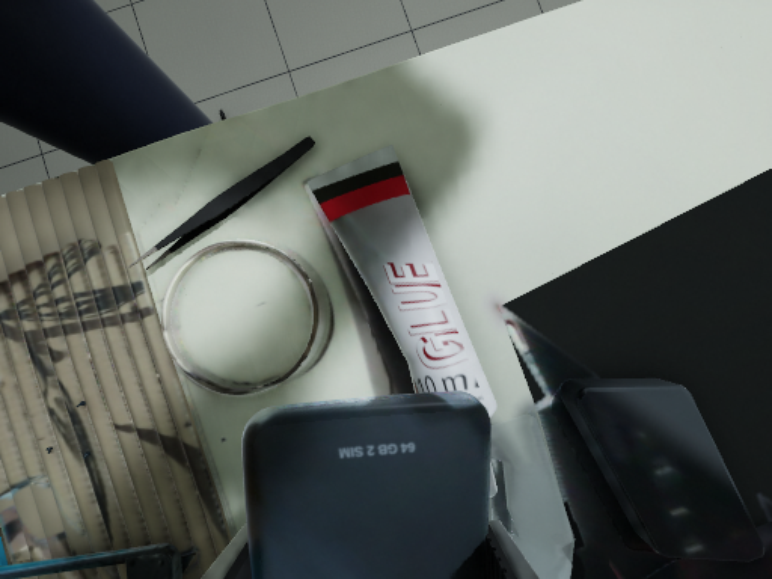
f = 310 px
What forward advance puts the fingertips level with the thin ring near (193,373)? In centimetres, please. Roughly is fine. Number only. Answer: 4
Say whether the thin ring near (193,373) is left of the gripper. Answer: yes
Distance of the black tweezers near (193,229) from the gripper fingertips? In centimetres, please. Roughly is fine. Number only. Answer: 17
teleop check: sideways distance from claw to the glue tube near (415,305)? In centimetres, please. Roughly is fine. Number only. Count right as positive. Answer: 2
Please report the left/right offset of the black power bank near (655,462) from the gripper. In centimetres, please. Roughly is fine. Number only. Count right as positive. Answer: 14
